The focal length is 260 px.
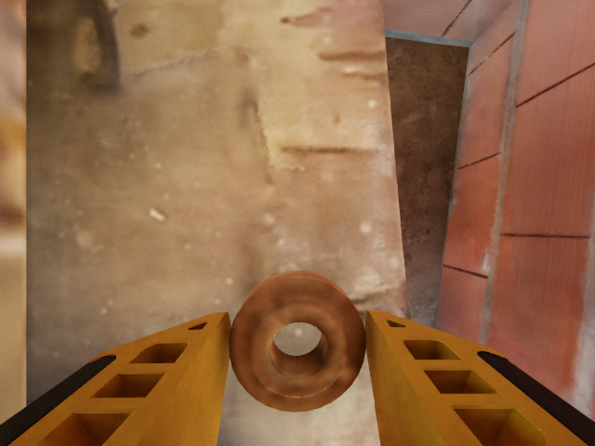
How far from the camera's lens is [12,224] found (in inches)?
4.17

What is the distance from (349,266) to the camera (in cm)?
11.4

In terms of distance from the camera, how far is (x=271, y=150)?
0.375 feet

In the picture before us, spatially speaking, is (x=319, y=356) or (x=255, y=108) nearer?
(x=319, y=356)

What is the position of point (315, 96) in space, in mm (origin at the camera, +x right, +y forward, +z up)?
(8, 114, 57)

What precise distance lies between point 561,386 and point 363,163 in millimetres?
573

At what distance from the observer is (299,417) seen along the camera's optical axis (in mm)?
113

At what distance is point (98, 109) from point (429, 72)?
3.139ft

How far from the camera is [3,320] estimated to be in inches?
4.00

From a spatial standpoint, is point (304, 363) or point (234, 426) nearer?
point (304, 363)

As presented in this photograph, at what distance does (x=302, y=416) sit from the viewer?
0.372 feet

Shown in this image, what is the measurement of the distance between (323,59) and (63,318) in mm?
164

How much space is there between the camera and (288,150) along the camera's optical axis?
11.4 centimetres

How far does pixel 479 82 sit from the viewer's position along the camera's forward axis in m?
0.731

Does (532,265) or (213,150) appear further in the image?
(532,265)

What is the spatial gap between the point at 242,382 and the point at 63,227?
0.105m

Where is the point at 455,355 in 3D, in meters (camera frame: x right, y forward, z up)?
(0.038, 0.062, -0.032)

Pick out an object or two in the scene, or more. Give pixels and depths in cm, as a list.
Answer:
- round washer (310, 297): 8.1 cm
